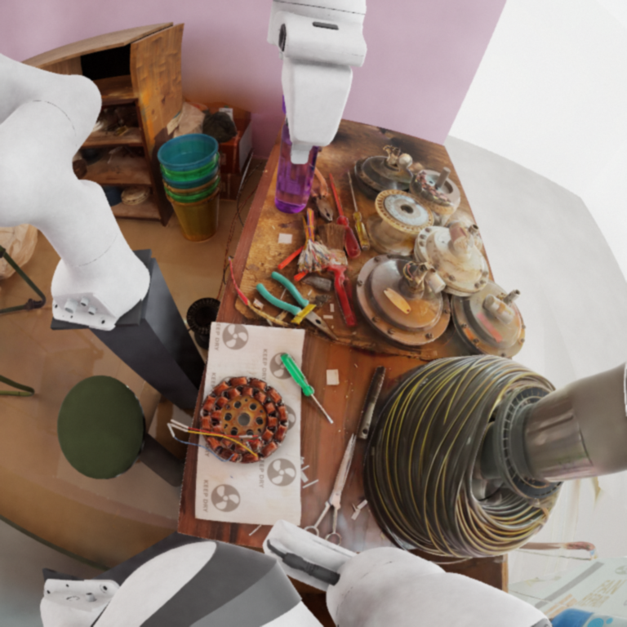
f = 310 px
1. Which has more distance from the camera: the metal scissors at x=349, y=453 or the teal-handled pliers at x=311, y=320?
The teal-handled pliers.
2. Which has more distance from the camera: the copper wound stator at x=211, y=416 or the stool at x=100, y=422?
The stool.
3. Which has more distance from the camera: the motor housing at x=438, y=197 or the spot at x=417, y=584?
The motor housing at x=438, y=197.
